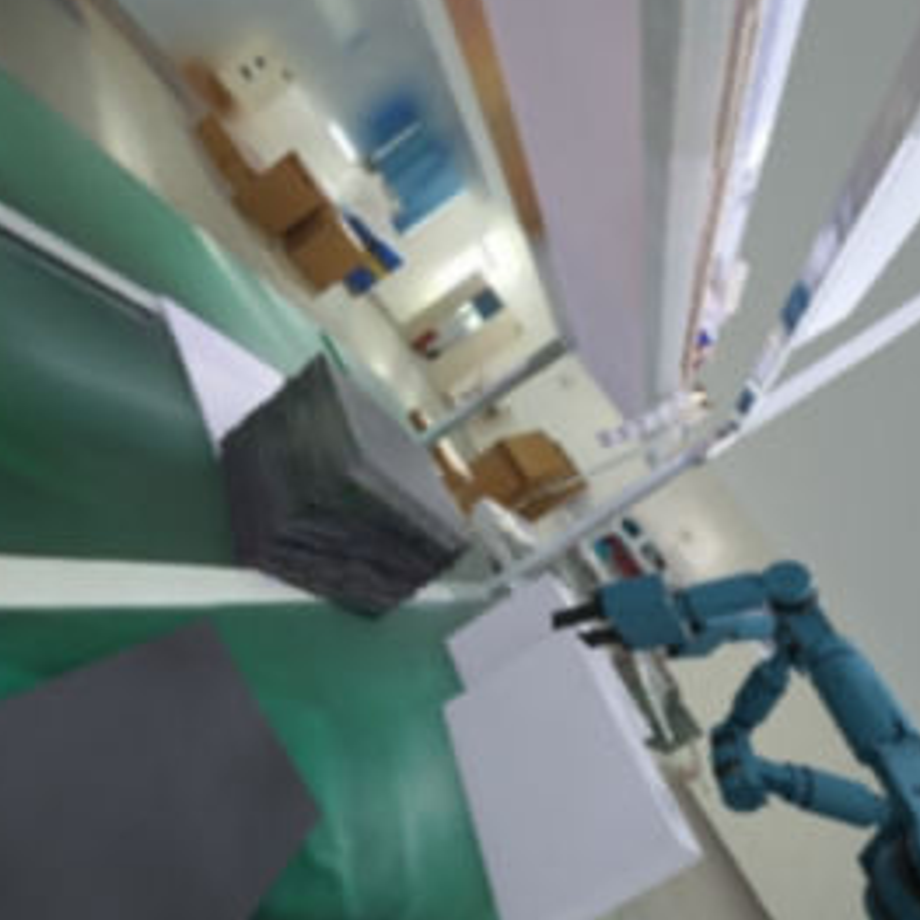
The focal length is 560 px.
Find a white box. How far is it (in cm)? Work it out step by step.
Pixel: (592, 792)
Endpoints: (475, 830), (640, 741)
Apparent size = √((640 − 475)² + (830 − 741)²) = 187 px
Physical size ≈ 22.5 cm
Distance from the camera = focal length × physical size / apparent size = 560 × 22.5 / 187 = 67.4 cm
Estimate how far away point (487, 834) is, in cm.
66.2
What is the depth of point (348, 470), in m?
0.56
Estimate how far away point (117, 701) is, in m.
0.36
